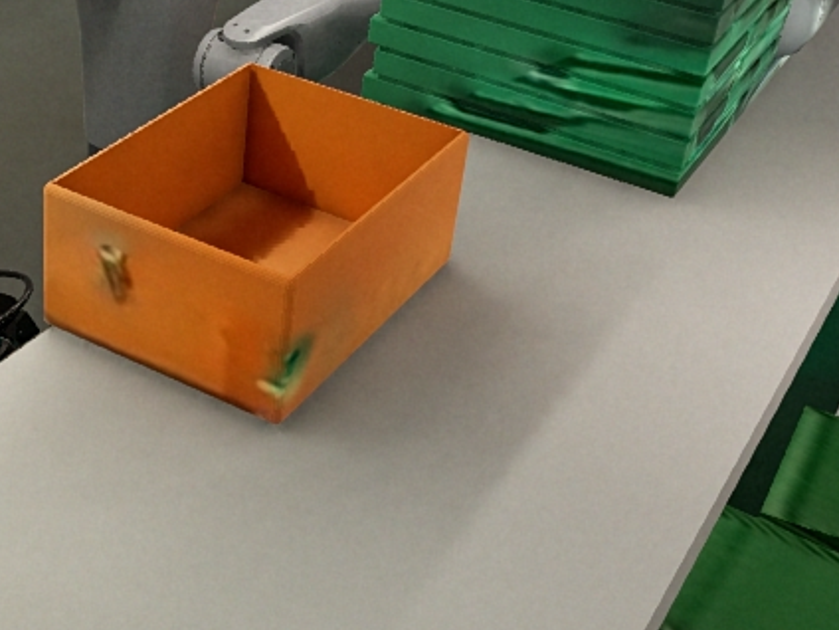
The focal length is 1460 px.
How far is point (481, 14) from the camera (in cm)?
117.9
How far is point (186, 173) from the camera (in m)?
1.04
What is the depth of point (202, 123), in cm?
103.2
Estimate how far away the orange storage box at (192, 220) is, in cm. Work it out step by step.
True span ≈ 25.3 cm
Endpoints: (57, 177), (415, 292)
Span in the image = sqrt((415 - 57)^2 + (292 - 177)^2) = 376 px
Distance from the camera = focal length * true span / span in the image = 1460 * 25.3 / 376 = 98.2 cm
